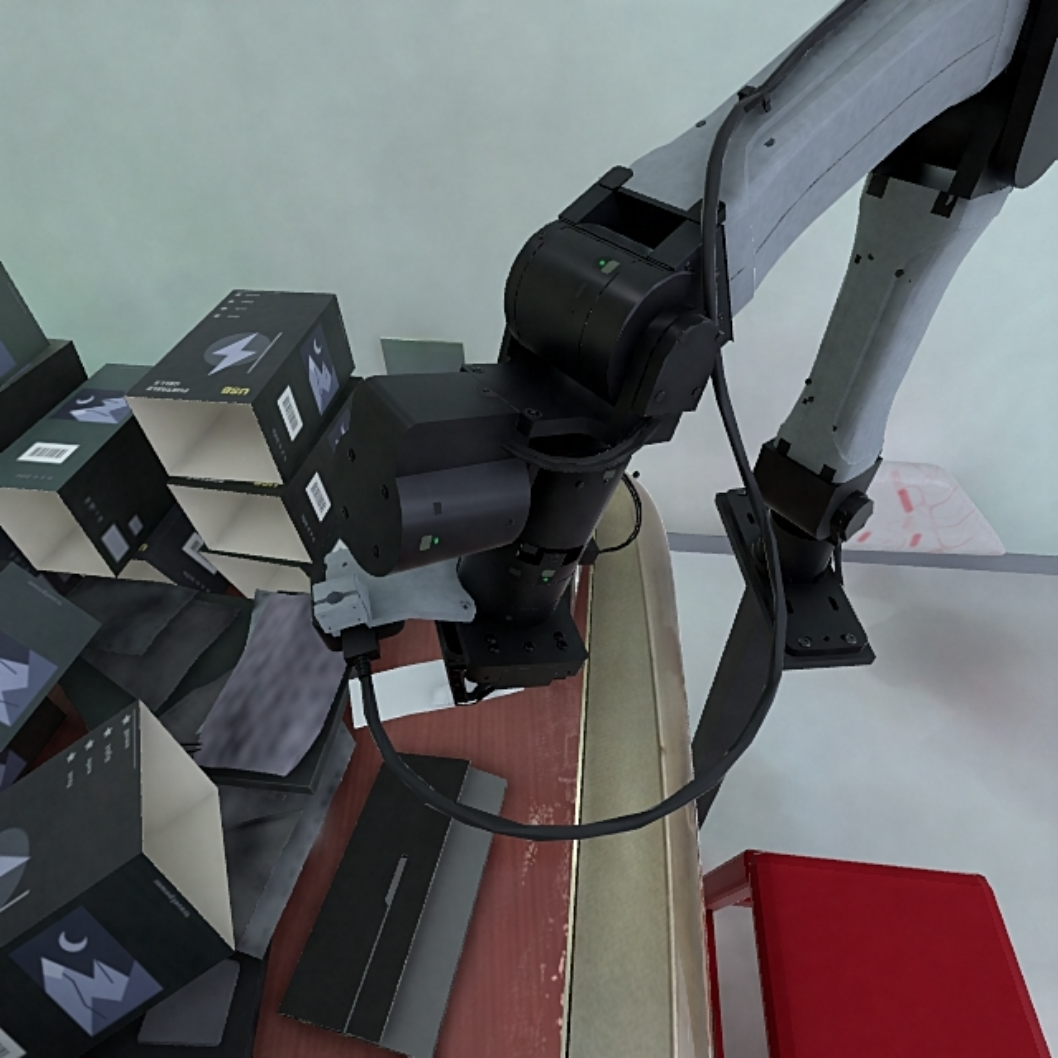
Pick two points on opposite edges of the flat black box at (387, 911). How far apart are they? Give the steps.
Real size ~ 9.8 cm
Endpoints: (329, 887), (464, 943)
Size in the image = sqrt((464 - 329)**2 + (943 - 887)**2) = 146 px
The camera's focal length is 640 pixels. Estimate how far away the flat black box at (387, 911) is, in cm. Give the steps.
Distance = focal length * real size / size in the image = 640 * 9.8 / 146 = 43.0 cm
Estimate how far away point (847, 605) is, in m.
0.56
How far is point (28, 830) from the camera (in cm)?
37.6
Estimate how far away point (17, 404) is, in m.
0.54
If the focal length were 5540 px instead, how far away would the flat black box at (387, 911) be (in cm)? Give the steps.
Distance = focal length * real size / size in the image = 5540 * 9.8 / 146 = 371.9 cm
